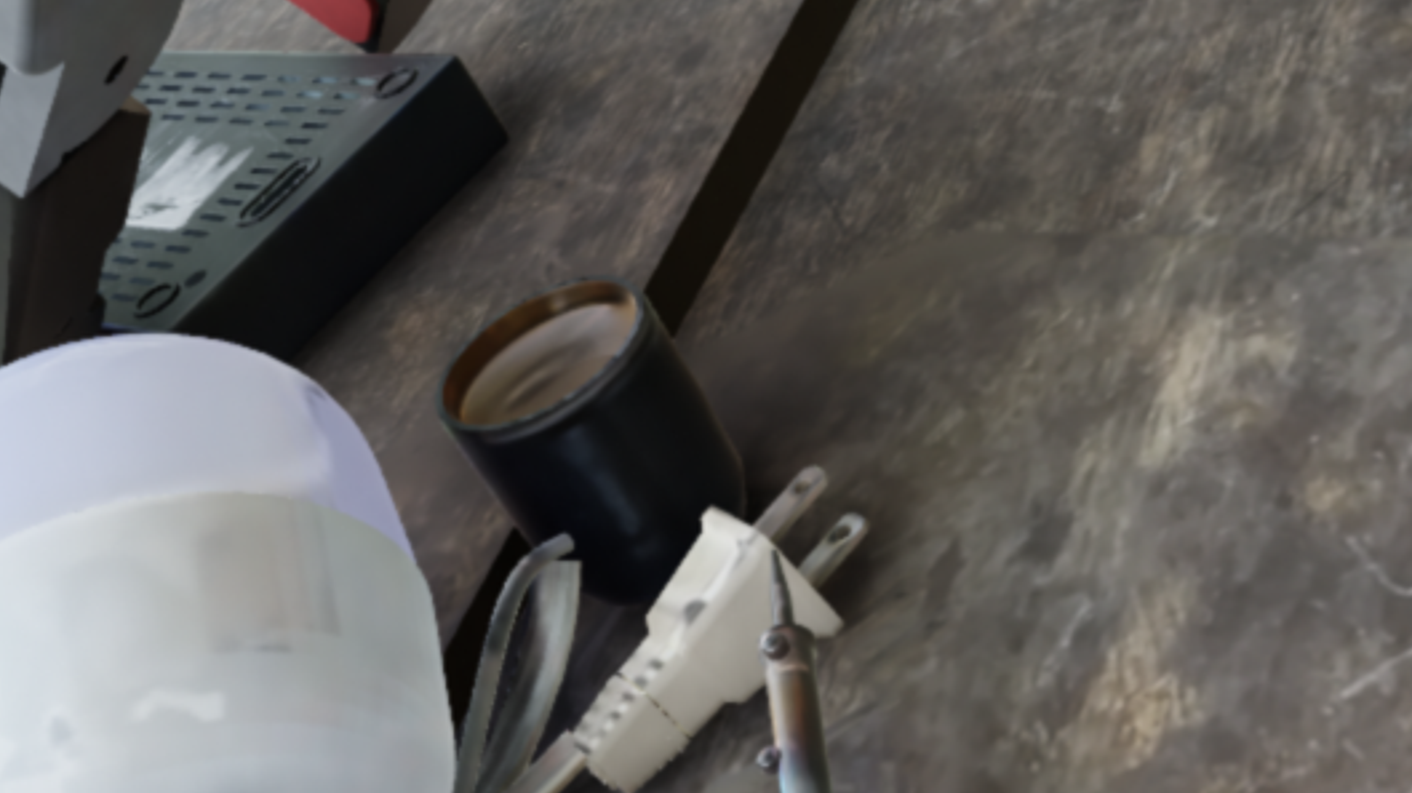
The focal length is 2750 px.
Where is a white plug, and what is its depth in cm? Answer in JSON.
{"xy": [687, 623], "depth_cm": 43.7}
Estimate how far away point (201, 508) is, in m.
0.394
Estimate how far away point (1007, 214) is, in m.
0.535
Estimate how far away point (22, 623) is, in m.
0.380
